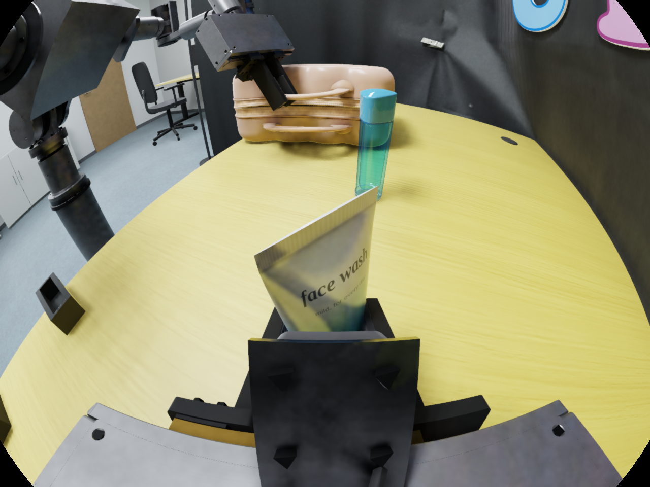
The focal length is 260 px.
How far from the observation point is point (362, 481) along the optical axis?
33 mm

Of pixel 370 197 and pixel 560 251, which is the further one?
pixel 560 251

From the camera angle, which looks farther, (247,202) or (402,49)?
(402,49)

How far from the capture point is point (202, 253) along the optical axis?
25.8cm

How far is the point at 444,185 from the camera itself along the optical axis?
0.365m

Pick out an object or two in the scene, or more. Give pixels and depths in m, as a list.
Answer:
- translucent bottle (368,164): 0.285 m

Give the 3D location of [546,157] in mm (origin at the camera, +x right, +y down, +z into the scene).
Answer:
(633, -247, 533)

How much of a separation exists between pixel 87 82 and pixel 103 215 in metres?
0.386

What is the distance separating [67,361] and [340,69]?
538 millimetres

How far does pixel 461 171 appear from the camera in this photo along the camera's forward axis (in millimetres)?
405

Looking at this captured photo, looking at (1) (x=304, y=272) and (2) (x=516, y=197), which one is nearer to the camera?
(1) (x=304, y=272)

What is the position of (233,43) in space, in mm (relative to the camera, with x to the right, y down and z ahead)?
(-124, -270, 266)

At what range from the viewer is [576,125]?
34.4cm

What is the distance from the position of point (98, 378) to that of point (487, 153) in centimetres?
72.8

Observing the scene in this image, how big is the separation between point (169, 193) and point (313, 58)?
3.409 feet

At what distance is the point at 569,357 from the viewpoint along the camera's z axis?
15.4 centimetres

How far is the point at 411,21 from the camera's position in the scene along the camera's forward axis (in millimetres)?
769

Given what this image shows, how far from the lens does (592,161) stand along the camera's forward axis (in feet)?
1.039
